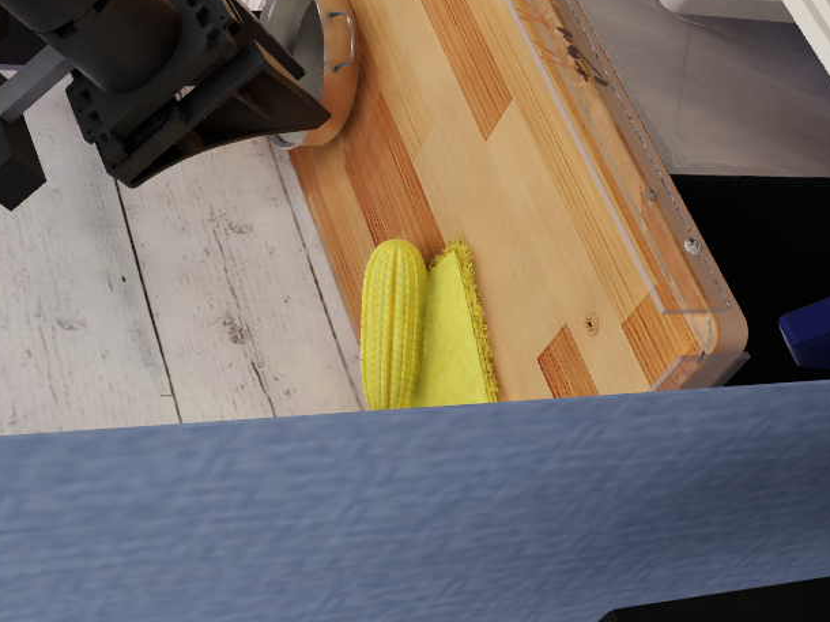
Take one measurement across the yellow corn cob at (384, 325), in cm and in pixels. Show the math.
True span: about 3.3 cm
Opposite edges: (360, 325), (424, 325)
Span in the image = 424 - 360 = 64 px
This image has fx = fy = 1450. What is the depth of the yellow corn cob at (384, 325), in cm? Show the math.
Distance = focal length * true span / span in the image = 1450 * 3.3 / 64 = 74.8 cm
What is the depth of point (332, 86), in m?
0.819
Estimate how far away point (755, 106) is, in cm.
67.2
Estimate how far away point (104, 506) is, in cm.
45.7
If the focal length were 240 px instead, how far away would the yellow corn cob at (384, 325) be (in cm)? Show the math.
Distance = focal length * true span / span in the image = 240 * 3.3 / 64 = 12.4 cm
